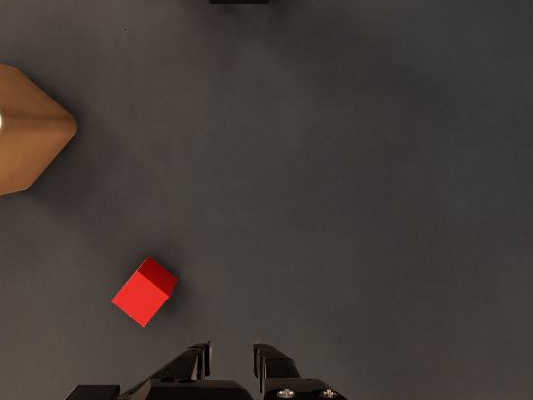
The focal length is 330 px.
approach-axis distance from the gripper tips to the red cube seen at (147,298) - 8.4 cm
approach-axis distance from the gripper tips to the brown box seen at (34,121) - 4.0 cm
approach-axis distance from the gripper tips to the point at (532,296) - 11.0 cm
